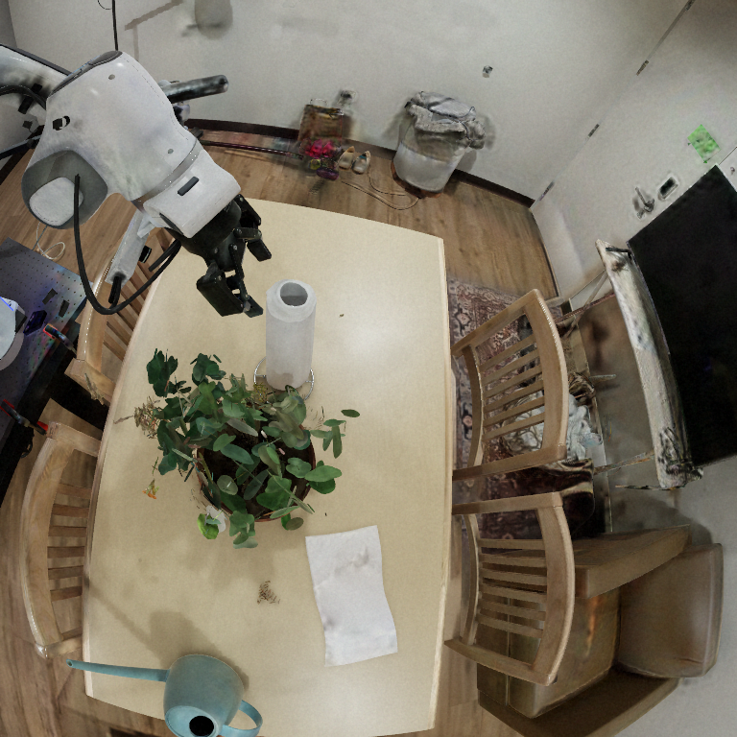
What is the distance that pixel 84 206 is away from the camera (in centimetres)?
22.6

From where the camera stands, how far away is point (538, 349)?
35.29 inches

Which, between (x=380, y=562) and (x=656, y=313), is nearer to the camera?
(x=380, y=562)

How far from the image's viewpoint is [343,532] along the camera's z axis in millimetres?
652

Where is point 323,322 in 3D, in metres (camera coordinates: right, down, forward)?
(-0.102, -0.104, 0.819)

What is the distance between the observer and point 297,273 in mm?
853

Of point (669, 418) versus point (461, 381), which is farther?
point (461, 381)

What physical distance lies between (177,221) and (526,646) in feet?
4.97

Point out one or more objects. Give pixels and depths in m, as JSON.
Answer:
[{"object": "white paper sheet", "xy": [357, 620], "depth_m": 0.583}, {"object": "white paper towel roll", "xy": [290, 336], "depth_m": 0.522}, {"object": "dining chair", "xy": [28, 536], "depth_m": 0.386}, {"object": "potted plant", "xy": [262, 439], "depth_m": 0.607}, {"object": "teal watering can", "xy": [212, 703], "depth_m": 0.350}]

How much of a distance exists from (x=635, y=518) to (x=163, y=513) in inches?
77.58

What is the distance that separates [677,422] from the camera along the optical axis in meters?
1.09

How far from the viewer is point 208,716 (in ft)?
1.06

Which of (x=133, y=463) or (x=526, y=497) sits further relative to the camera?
(x=526, y=497)

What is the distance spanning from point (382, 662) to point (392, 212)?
2.18 m

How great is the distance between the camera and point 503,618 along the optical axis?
3.665 feet

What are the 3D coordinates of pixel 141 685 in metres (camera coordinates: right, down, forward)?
(-0.446, 0.624, 0.411)

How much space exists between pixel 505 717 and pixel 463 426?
1.37 m

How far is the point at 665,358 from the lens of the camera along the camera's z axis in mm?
1207
